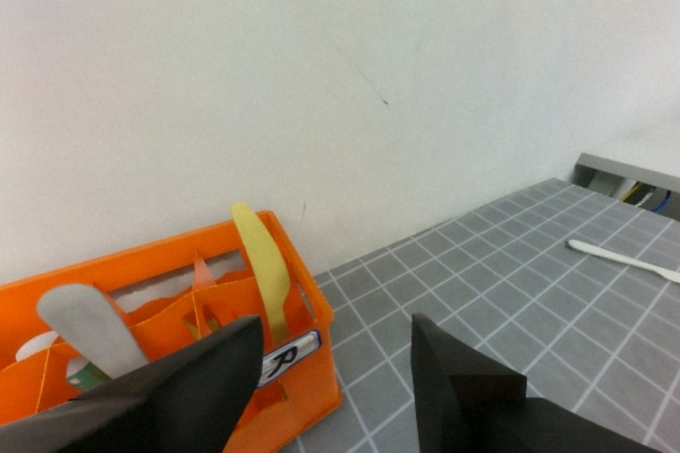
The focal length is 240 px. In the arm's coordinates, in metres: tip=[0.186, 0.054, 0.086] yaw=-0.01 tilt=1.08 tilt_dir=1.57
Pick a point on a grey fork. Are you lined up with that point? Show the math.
Grey fork: at (77, 312)
Spot straight below the gripper: (352, 445)
Offset right in the image ≈ -0.134 m
Offset up in the image ≈ 0.024 m
Image right, in the arm's axes = (cos(yaw), sin(yaw)) = (cos(-0.01), sin(-0.01)) = (1.000, -0.010)
Image up, in the arm's axes = (-sin(yaw), cos(yaw)) = (0.010, 1.000)
Move = offset right × image right + offset up × image up = -0.134 × (1.000, -0.010) + 0.024 × (0.010, 1.000) = (-0.134, 0.025) m
New position = tip + move = (0.186, 0.054) + (-0.134, 0.025) = (0.052, 0.079) m
Length of the move = √((-0.134)² + 0.025²) = 0.136 m
Lined up (within 0.02 m)? 0.136 ≥ 0.02, so no
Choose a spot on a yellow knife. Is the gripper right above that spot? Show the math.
Yellow knife: at (273, 273)
Spot straight below the gripper: (352, 445)
Offset right in the image ≈ -0.055 m
Offset up in the image ≈ 0.069 m
Image right, in the arm's axes = (cos(yaw), sin(yaw)) = (cos(-0.01), sin(-0.01)) = (1.000, -0.010)
Image up, in the arm's axes = (-sin(yaw), cos(yaw)) = (0.010, 1.000)
Move = offset right × image right + offset up × image up = -0.055 × (1.000, -0.010) + 0.069 × (0.010, 1.000) = (-0.054, 0.070) m
New position = tip + move = (0.186, 0.054) + (-0.054, 0.070) = (0.132, 0.124) m
Length of the move = √((-0.054)² + 0.070²) = 0.088 m
Lined up (within 0.02 m)? 0.088 ≥ 0.02, so no
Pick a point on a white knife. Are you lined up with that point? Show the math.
White knife: at (618, 257)
Spot straight below the gripper: (352, 445)
Offset right in the image ≈ 0.368 m
Offset up in the image ≈ 0.199 m
Image right, in the arm's axes = (cos(yaw), sin(yaw)) = (cos(-0.01), sin(-0.01)) = (1.000, -0.010)
Image up, in the arm's axes = (-sin(yaw), cos(yaw)) = (0.010, 1.000)
Move = offset right × image right + offset up × image up = 0.368 × (1.000, -0.010) + 0.199 × (0.010, 1.000) = (0.370, 0.195) m
New position = tip + move = (0.186, 0.054) + (0.370, 0.195) = (0.556, 0.249) m
Length of the move = √(0.370² + 0.195²) = 0.418 m
Lined up (within 0.02 m)? 0.418 ≥ 0.02, so no
